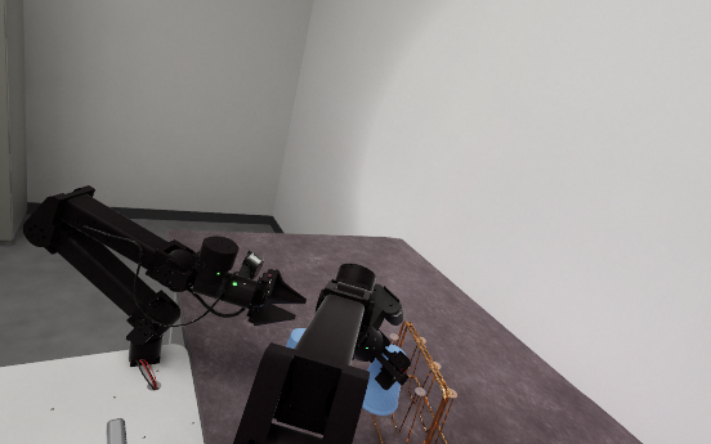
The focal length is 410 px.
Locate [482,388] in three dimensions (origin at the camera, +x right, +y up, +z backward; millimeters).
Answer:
(328, -429, -1052)

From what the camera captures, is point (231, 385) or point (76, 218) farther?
point (231, 385)

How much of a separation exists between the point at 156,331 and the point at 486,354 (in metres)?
0.872

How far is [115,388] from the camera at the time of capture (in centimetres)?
81.5

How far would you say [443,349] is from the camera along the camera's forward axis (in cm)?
117.1

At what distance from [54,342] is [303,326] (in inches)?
54.91

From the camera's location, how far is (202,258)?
0.773 meters

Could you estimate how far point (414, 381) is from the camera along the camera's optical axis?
3.332 feet

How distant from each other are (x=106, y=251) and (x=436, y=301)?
989 mm

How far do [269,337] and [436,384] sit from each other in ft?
1.412

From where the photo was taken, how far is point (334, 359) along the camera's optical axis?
352 mm

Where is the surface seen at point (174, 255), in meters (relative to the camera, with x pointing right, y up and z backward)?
(-0.341, -0.064, -0.800)

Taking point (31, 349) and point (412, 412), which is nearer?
point (412, 412)

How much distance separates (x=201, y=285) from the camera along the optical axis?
0.789 meters

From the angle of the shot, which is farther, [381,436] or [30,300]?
[30,300]

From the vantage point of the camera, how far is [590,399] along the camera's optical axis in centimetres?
111.8

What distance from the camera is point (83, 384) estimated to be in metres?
0.807
